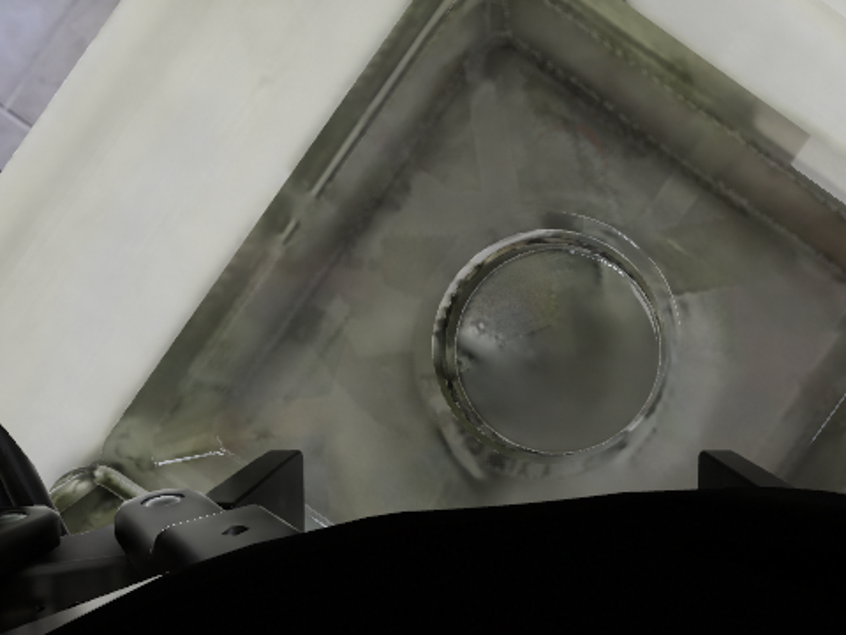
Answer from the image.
What side-to-side motion aligns the claw with the burner cap at (527, 321)? Answer: Right 1.1 centimeters
how far do the fingers have to go forward to get to the burner cap at (527, 321) Answer: 4.2 centimeters
How far do I shift left or right to line up with the point at (256, 334)? Answer: Left 8.2 centimeters
